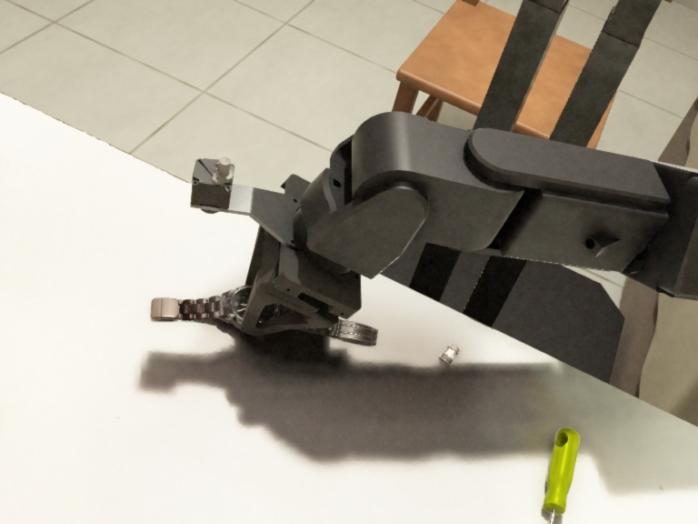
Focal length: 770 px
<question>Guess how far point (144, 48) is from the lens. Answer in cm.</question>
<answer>210 centimeters</answer>
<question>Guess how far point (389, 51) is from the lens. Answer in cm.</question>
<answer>235 centimeters</answer>
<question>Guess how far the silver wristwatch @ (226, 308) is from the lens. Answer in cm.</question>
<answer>61 centimeters</answer>
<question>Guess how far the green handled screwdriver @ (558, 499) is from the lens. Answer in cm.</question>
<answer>54 centimeters</answer>
